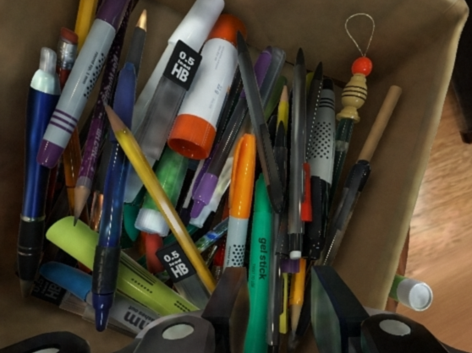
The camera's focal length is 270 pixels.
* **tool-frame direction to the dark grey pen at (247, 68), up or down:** up
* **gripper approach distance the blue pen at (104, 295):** 4 cm
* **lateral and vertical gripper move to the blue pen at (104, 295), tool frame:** 9 cm to the left and 2 cm down
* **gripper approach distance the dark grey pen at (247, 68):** 9 cm
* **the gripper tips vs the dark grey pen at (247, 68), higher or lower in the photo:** lower
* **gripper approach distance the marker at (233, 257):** 7 cm
